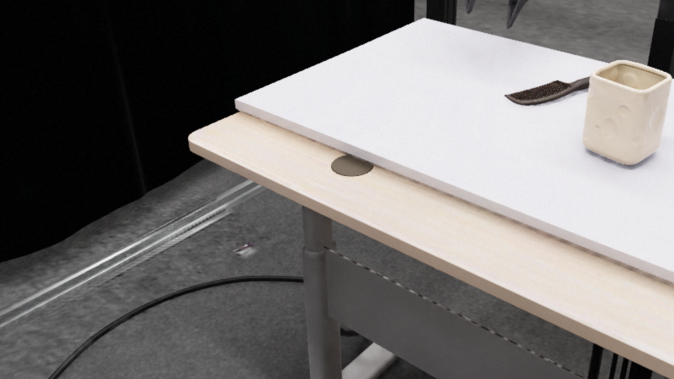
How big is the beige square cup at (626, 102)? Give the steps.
True span ≈ 13.5 cm
Edge pixels: (616, 161), (633, 62)
Apparent span = √((633 - 616)² + (161 - 62)²) = 100 px
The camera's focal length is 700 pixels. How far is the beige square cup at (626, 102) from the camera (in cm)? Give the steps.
Distance = focal length · true span / apparent span = 700 · 13.5 / 100 = 94.5 cm
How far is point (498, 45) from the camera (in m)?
1.29
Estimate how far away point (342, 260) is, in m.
1.12
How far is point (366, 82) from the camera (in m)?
1.13
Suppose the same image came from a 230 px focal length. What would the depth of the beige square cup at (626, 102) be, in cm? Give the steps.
Distance = focal length · true span / apparent span = 230 · 13.5 / 100 = 31.1 cm
